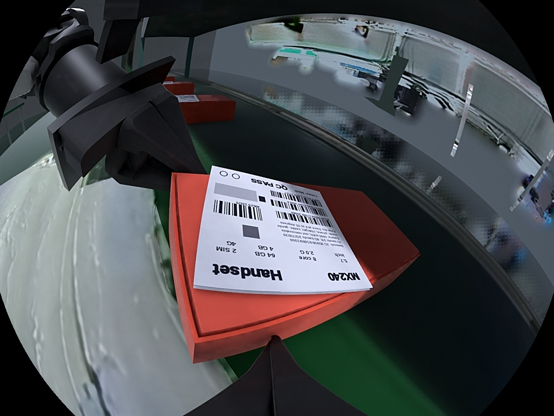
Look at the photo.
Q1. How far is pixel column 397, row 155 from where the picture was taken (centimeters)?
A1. About 56.5 cm

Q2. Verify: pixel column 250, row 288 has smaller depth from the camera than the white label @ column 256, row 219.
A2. Yes

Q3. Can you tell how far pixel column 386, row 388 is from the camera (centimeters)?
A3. About 8.9 cm

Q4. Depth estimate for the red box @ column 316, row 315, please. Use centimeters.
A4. About 8.0 cm

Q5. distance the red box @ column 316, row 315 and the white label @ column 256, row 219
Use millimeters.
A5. About 52 mm

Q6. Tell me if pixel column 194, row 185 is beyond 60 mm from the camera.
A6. Yes

